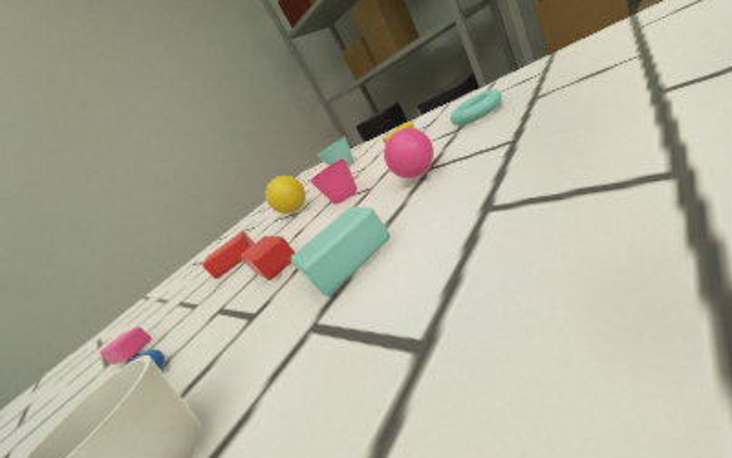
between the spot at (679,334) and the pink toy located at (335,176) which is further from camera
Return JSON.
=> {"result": "pink toy located at (335,176)"}
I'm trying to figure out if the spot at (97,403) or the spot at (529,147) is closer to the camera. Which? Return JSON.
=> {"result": "spot at (97,403)"}
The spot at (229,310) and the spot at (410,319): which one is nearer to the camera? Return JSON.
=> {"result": "spot at (410,319)"}
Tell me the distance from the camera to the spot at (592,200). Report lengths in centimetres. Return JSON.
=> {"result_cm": 10.5}
